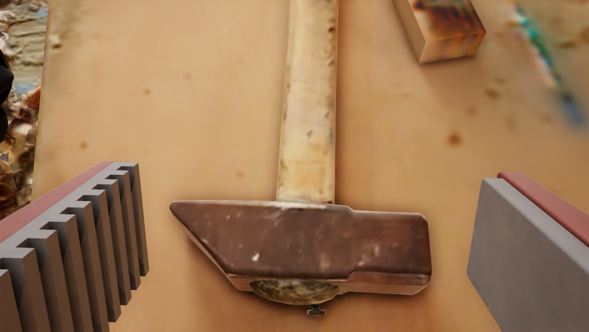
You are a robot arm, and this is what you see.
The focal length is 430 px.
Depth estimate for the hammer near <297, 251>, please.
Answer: 107 mm
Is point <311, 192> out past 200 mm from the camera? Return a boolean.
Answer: false
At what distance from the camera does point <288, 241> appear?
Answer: 108 mm
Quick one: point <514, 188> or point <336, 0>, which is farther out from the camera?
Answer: point <336, 0>
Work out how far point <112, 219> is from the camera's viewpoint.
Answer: 62 mm
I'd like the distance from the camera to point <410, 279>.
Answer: 105 mm
